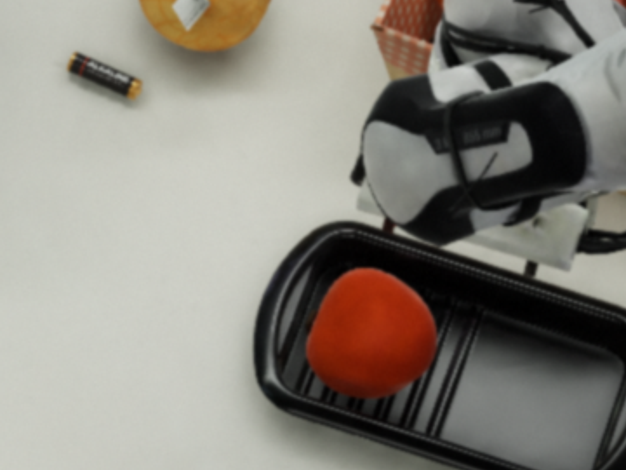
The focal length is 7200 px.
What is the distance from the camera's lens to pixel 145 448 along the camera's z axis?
4.532 metres

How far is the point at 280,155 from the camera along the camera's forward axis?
466.6cm

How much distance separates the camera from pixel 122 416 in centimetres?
454.3

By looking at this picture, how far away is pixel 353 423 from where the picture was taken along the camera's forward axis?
14.839 feet

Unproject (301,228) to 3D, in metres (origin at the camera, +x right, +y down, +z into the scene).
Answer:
(-0.007, -0.004, 4.637)

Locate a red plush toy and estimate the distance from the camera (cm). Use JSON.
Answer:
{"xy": [359, 357], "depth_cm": 450.1}

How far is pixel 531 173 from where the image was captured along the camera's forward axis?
13.237 ft

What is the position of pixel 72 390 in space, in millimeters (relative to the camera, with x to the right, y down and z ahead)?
(-152, 98, 4550)

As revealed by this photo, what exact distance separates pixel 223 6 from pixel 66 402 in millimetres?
289

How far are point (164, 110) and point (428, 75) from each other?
1.686ft

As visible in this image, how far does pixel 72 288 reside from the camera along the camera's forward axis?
4592mm

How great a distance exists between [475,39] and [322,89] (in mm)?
487

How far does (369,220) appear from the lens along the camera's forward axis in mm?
4646

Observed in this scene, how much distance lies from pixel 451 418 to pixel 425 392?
2.4 cm

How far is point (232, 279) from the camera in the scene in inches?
181.47
